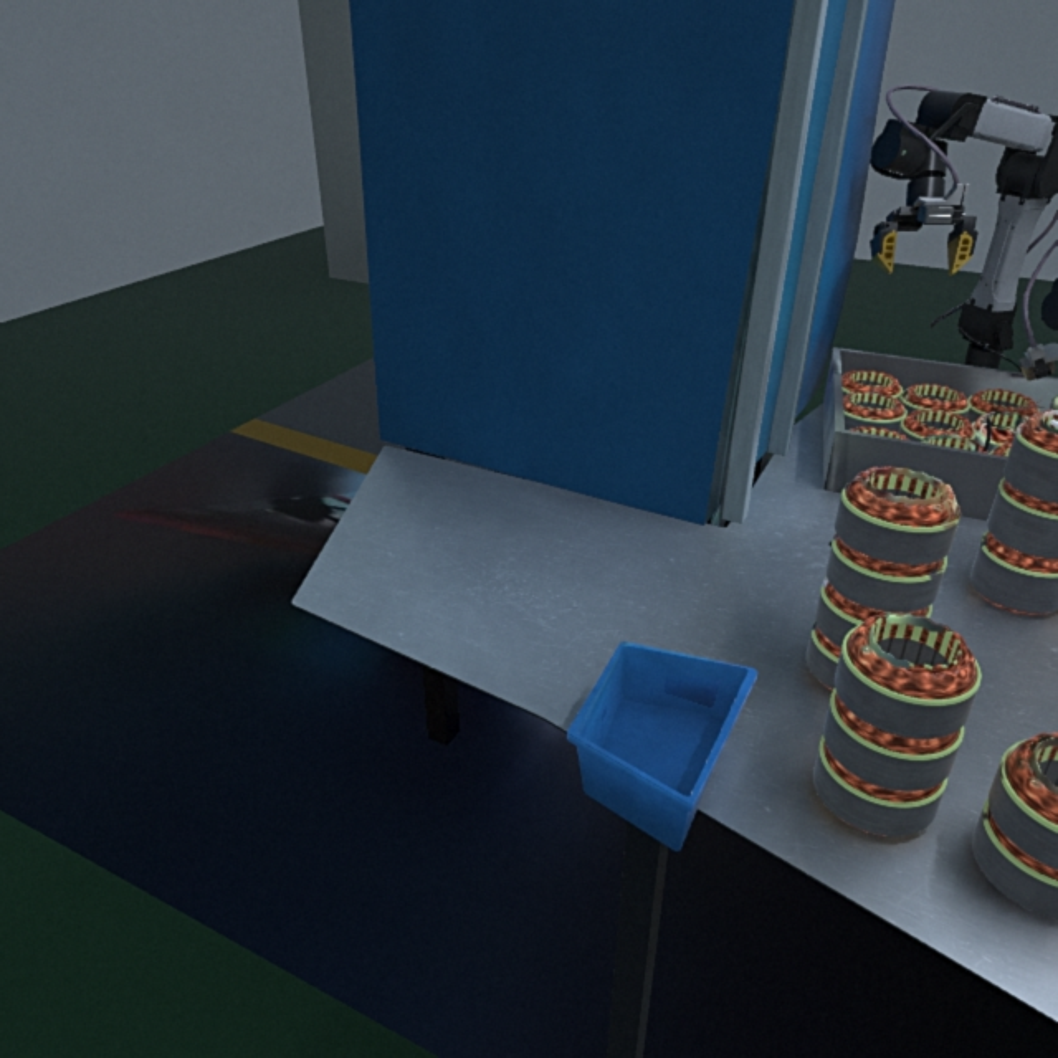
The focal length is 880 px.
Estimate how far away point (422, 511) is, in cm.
131.4
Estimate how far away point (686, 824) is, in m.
0.776
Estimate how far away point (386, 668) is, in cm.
208.2
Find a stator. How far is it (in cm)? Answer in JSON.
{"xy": [911, 586], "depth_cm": 87.3}
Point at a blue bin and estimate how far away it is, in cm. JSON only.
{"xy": [645, 779], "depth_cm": 76.1}
